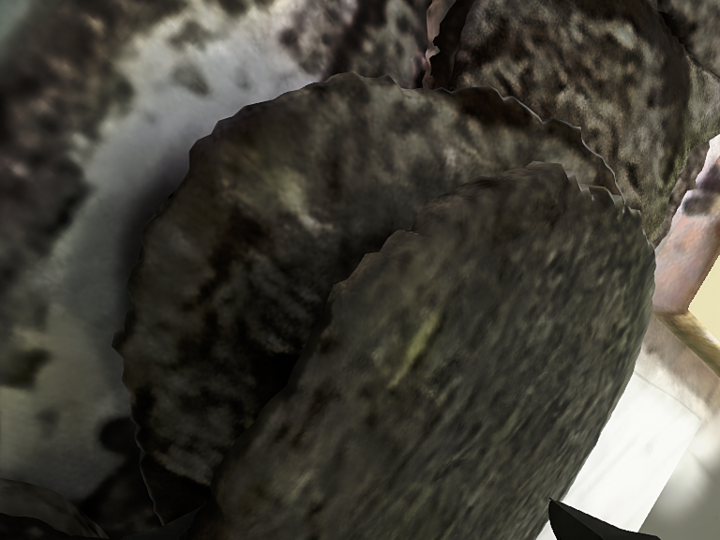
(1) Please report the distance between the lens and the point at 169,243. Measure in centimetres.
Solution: The camera is 15 cm from the point at 169,243.
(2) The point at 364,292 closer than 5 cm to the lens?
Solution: No
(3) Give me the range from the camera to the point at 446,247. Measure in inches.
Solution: It's about 5 in away.
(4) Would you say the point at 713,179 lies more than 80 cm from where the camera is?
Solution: No
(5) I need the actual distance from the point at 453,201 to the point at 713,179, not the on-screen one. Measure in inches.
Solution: approx 13 in
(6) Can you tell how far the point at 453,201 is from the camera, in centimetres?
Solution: Looks like 12 cm.
